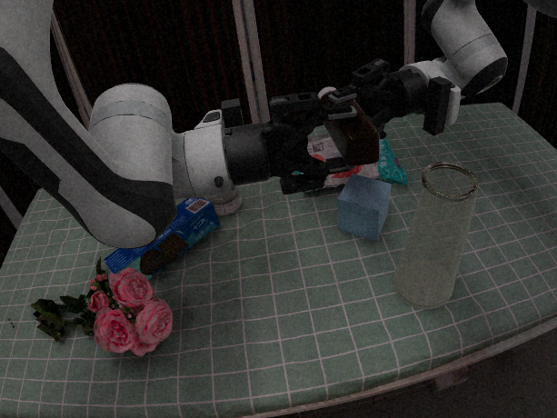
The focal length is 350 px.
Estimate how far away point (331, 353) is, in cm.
44.9
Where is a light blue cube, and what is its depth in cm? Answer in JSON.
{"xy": [354, 203], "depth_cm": 54.7}
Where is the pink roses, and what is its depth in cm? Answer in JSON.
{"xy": [121, 322], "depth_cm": 41.6}
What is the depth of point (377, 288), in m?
0.514
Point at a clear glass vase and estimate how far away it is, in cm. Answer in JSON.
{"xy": [431, 230], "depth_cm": 39.3}
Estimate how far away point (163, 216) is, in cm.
30.7
